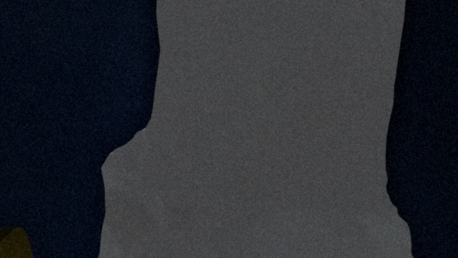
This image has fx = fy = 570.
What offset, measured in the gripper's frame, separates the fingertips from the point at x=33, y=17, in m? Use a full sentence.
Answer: Relative to the gripper's fingertips, the point at x=33, y=17 is positioned 0.037 metres to the left, 0.033 metres up and 0.019 metres forward.
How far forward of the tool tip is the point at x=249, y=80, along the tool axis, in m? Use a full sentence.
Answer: Only counting the approach direction, the point at x=249, y=80 is forward of the fingertip plane by 0.009 metres.
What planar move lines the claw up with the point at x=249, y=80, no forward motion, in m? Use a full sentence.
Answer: For the TCP to aim directly at the point at x=249, y=80, the required in-plane correction is 0.000 metres to the left and 0.026 metres up.
